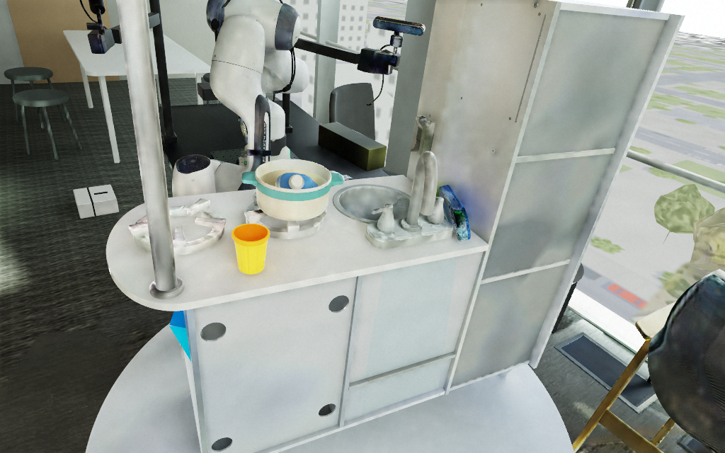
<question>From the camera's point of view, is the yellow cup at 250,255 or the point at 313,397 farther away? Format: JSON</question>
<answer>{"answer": "point at 313,397"}</answer>
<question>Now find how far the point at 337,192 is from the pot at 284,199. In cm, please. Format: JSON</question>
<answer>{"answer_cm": 20.6}</answer>
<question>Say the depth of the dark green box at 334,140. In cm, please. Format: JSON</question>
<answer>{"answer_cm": 183.8}</answer>
